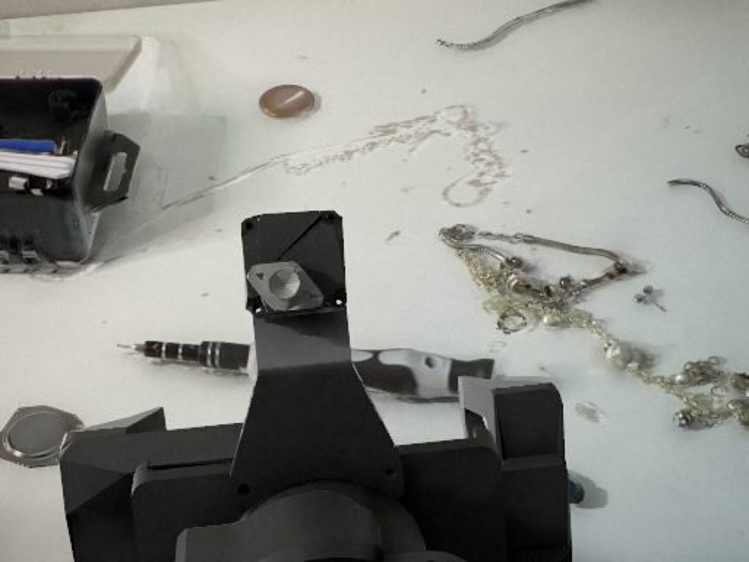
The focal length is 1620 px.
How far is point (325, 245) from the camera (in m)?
0.411
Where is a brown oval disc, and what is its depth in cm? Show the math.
Pixel: (296, 100)
Edges: (259, 102), (314, 102)
Apparent span = 314 − 259 = 55 px
Actual span ≈ 2.8 cm
Distance = focal length × actual span / apparent span = 1620 × 2.8 / 55 = 82.5 cm
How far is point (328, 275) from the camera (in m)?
0.411
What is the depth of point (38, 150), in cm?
72.9
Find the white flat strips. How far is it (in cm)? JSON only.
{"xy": [37, 160], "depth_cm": 71.8}
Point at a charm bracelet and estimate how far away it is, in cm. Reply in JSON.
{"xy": [509, 271], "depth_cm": 70.8}
